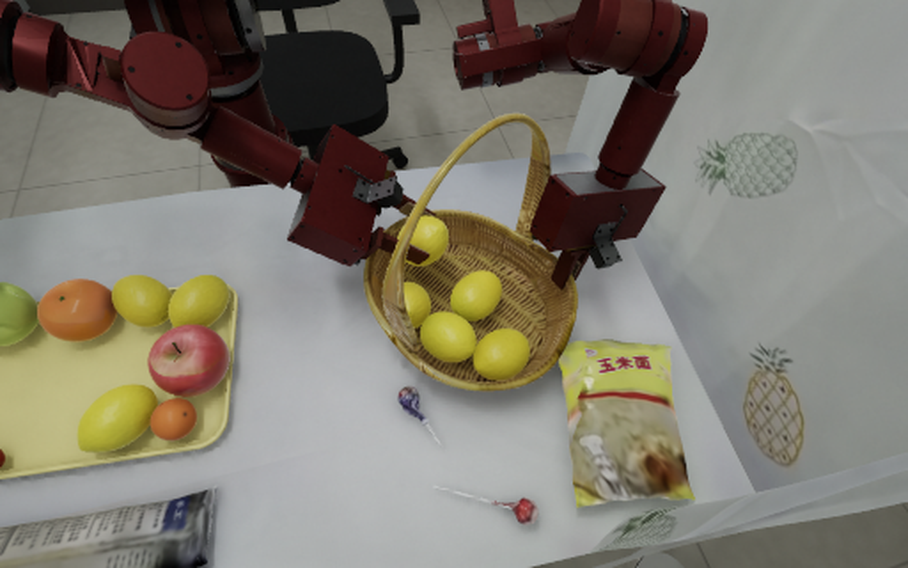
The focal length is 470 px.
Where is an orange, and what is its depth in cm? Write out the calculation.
Location: (82, 302)
Opposite edges: (77, 279), (77, 342)
Size in pixels = 342 - 279 = 63 px
Physical size ~ 7.6 cm
Depth = focal length * physical size / size in pixels = 470 * 7.6 / 63 = 56.7 cm
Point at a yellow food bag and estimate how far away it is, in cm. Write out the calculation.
Location: (600, 380)
Opposite edges: (616, 340), (634, 498)
Size in pixels = sqrt((634 - 616)**2 + (498 - 340)**2) = 159 px
Physical size ~ 18.5 cm
Depth = focal length * physical size / size in pixels = 470 * 18.5 / 159 = 54.7 cm
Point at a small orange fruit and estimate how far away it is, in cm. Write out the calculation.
Location: (180, 416)
Opposite edges: (173, 397), (173, 439)
Size in pixels = 439 - 397 = 42 px
Physical size ~ 4.5 cm
Depth = focal length * physical size / size in pixels = 470 * 4.5 / 42 = 50.4 cm
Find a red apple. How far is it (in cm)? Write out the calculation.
Location: (172, 359)
Opposite edges: (163, 335), (214, 386)
Size in pixels = sqrt((214 - 163)**2 + (386 - 335)**2) = 72 px
Physical size ~ 8.0 cm
Depth = focal length * physical size / size in pixels = 470 * 8.0 / 72 = 52.2 cm
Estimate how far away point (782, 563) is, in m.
1.159
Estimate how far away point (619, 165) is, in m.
0.479
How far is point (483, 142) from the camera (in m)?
1.933
